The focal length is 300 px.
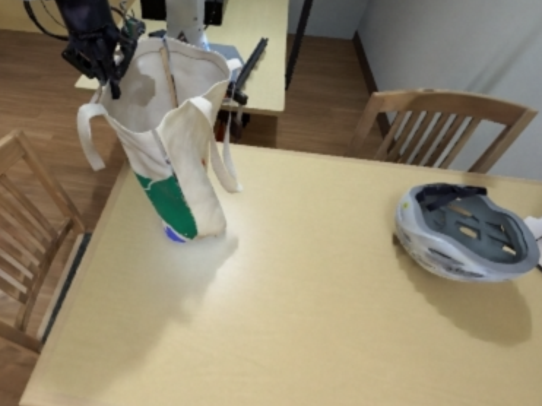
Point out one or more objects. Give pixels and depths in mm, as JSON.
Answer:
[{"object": "carrier bag", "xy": [142, 110], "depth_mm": 664}, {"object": "bike helmet", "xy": [449, 260], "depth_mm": 696}]

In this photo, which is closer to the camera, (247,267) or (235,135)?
(247,267)

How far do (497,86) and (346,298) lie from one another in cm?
137.2

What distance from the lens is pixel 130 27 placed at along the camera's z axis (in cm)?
109.6

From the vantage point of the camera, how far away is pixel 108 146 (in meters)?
1.869

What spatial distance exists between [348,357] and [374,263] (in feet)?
0.769

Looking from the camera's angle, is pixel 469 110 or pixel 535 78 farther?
pixel 535 78

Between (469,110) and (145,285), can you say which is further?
(469,110)

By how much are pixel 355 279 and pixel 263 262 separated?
20.2 cm

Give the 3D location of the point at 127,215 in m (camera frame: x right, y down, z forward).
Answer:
(-0.364, 0.030, 0.687)

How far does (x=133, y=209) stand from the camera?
0.702m

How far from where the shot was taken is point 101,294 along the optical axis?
54.9cm

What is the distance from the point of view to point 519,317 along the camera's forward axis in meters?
0.769

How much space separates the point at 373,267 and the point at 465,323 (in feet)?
0.622

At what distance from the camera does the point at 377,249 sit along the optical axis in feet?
2.632

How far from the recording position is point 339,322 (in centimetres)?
65.5

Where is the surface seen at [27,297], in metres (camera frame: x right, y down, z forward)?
(-0.692, 0.266, 0.692)

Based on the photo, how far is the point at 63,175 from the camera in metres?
1.624
